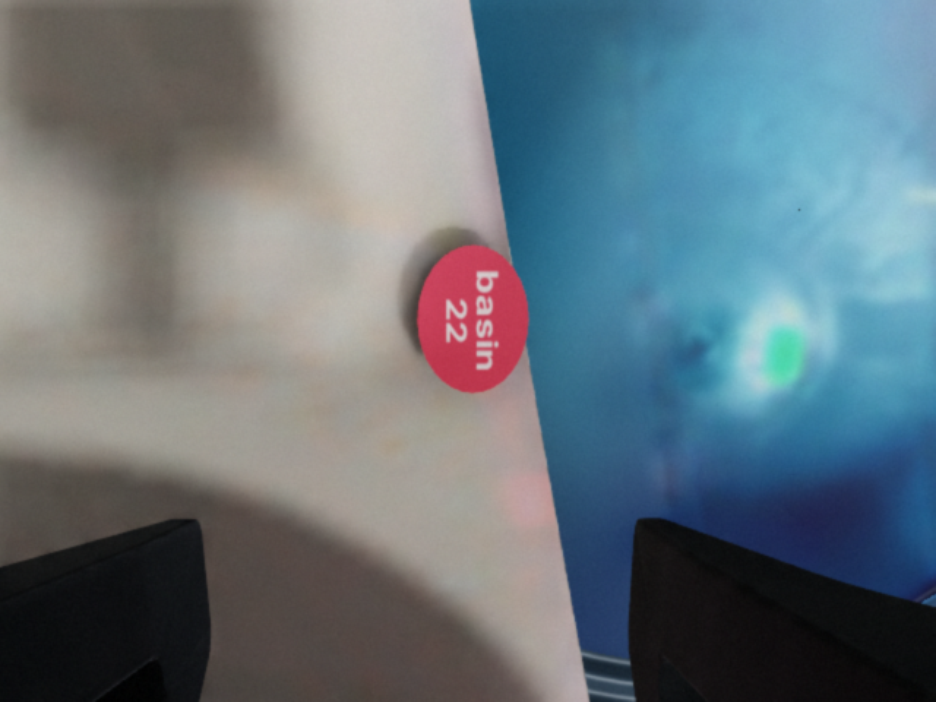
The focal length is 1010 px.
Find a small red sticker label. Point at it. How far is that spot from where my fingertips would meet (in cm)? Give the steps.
Where the fingertips would meet: at (419, 578), depth ≈ 9.8 cm
Small red sticker label: at (454, 302), depth ≈ 16.2 cm
Forward = object depth − fingertip depth = 16.2 − 9.8 = 6.4 cm
Right of the fingertips ≈ 0.3 cm
Down from the fingertips ≈ -3.0 cm
Total distance = √(forward² + right² + down²) = √(6.4² + 0.3² + (-3.0)²) = 7.1 cm
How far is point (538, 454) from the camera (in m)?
0.181
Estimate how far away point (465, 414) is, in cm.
17.8
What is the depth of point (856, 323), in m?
0.401
